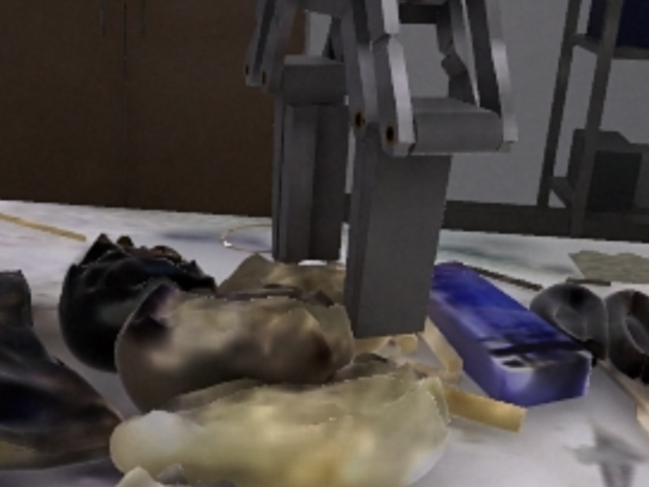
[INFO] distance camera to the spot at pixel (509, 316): 31.0 cm
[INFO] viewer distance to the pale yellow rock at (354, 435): 21.1 cm
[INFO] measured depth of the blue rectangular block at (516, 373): 27.1 cm
